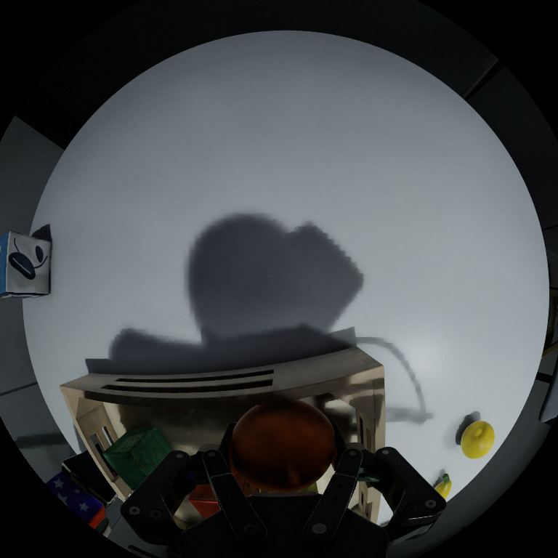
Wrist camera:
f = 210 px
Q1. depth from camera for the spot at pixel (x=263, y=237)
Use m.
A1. Close to 0.180 metres.

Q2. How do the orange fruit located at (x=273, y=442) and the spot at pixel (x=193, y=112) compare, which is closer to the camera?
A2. The orange fruit located at (x=273, y=442), I think.

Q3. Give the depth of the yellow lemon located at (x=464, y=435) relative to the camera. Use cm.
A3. Somewhere near 14.8 centimetres.

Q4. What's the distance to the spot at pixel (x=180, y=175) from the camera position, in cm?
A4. Depth: 18.5 centimetres.

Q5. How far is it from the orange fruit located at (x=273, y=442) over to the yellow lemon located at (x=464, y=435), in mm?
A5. That's roughly 276 millimetres.

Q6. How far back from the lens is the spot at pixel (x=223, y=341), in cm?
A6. Its depth is about 17.5 centimetres.

